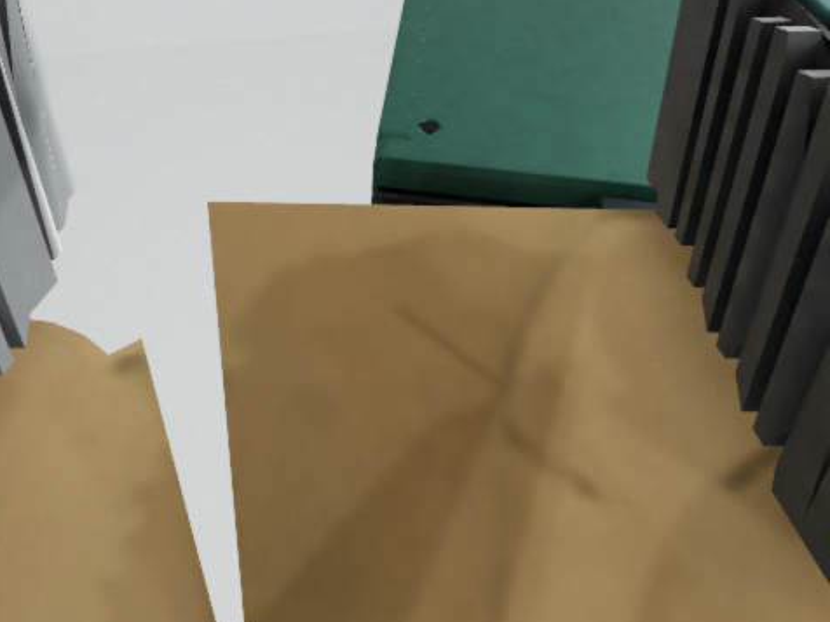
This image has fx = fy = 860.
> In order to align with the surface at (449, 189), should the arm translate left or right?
right
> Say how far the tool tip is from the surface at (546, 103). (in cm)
roughly 10.8 centimeters
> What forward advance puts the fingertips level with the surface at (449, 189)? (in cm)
roughly 7.1 centimeters
